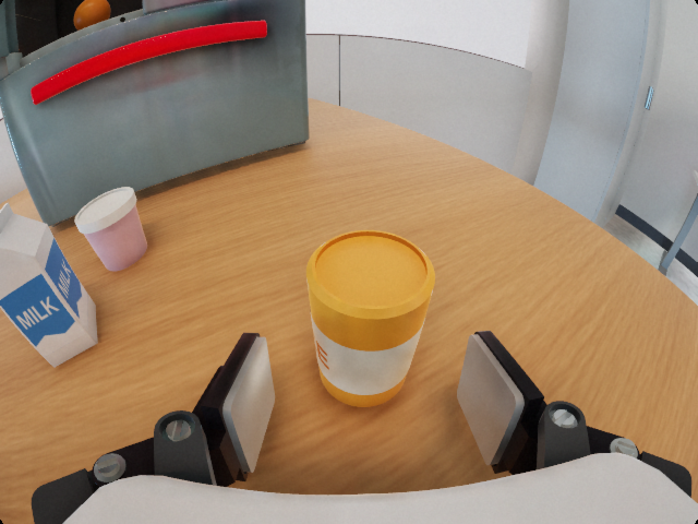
- the cylindrical container at <364, 345> range from camera: 9cm
- viewer distance to the toy milk carton at <58, 309>: 11cm
- closer one (the spot at <338, 392>, the spot at <77, 86>): the spot at <338, 392>
- camera proximity the spot at <585, 169> vs the spot at <177, 149>: the spot at <177, 149>
- the spot at <325, 468> camera distance: 10cm
